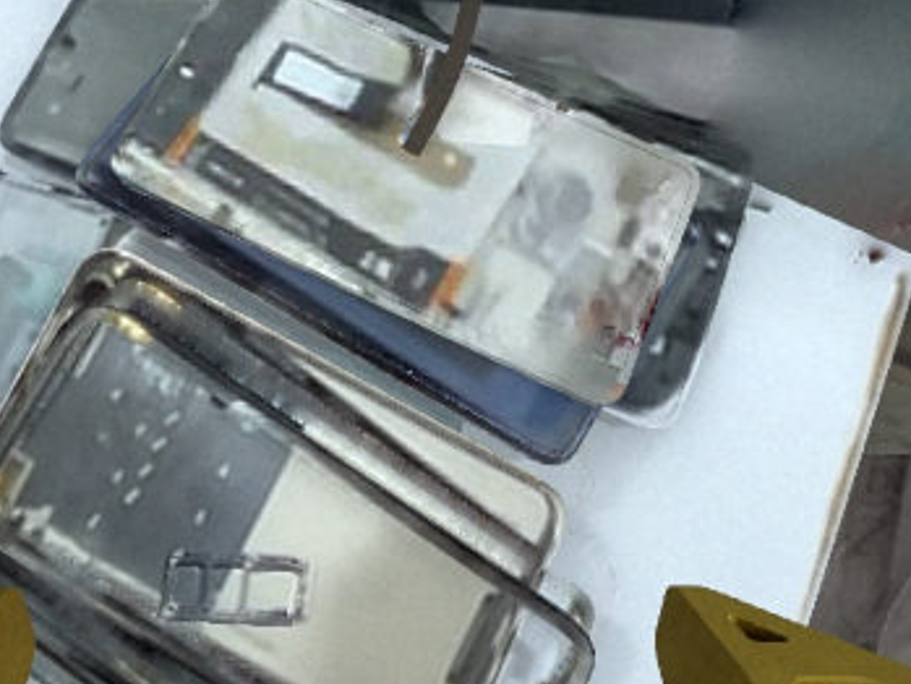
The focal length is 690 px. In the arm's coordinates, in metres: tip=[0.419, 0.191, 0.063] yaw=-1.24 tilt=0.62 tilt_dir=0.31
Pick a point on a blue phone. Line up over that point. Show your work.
Blue phone: at (523, 421)
Where the gripper would land: (349, 496)
Gap right in the image ≈ 0.045 m
Gap up in the image ≈ 0.020 m
Image right, in the arm's axes = (cos(yaw), sin(yaw)) = (cos(-1.24), sin(-1.24)) = (0.325, -0.946)
Image up, in the arm's axes = (-sin(yaw), cos(yaw)) = (0.946, 0.325)
Move = gap right * image right + gap up * image up = 0.045 * (0.325, -0.946) + 0.020 * (0.946, 0.325) = (0.034, -0.036) m
Goal = tip + move = (0.419, 0.191) + (0.034, -0.036) = (0.453, 0.155) m
Distance to move = sqrt(0.034^2 + (-0.036)^2) = 0.050 m
Lined up already (within 0.02 m)? 0.050 >= 0.02, so no
